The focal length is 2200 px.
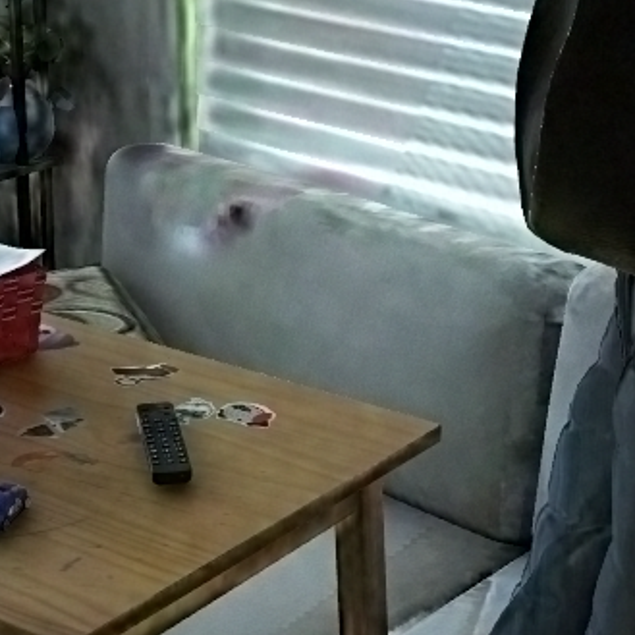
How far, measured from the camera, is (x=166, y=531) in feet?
5.84

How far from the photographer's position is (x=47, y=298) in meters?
3.21

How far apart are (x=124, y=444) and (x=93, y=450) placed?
1.13 inches

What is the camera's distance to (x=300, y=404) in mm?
2026

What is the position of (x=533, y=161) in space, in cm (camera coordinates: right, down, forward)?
(12.1, -8.7, 122.8)

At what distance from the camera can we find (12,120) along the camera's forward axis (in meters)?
3.67

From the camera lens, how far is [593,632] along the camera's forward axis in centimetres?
141.8

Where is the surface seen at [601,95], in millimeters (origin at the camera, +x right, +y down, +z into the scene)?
(151, -118, 1168)

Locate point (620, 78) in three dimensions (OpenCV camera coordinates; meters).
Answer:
(0.161, -0.127, 1.165)

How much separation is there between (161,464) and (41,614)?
0.25m

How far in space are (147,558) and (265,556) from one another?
17.0 cm

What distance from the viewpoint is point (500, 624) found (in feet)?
5.16

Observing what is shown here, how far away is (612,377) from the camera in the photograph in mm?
1466

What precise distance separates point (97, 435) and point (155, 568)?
266mm

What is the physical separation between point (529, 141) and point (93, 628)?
58.6 centimetres

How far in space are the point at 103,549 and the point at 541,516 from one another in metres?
0.39

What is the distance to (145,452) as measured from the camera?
1902mm

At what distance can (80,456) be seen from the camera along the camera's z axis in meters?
1.92
